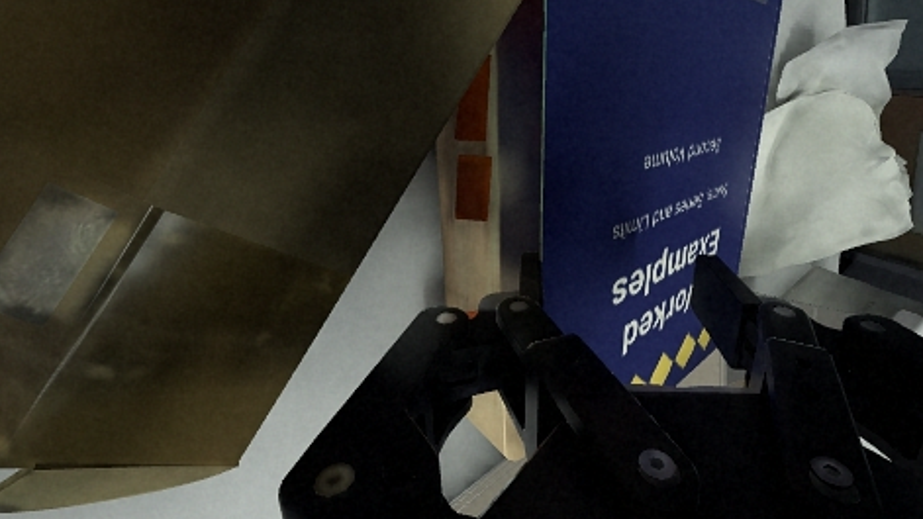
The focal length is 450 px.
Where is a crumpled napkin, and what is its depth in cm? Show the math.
Position in the image: (857, 59)
Opposite edges: (799, 56), (887, 77)
Size in the image = √((887 - 799)² + (77 - 56)²) = 90 px
Actual size ≈ 6.1 cm
Depth = focal length · actual size / size in the image = 450 · 6.1 / 90 = 30.5 cm
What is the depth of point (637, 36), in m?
0.160
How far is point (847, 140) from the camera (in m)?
0.326
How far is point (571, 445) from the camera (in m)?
0.079
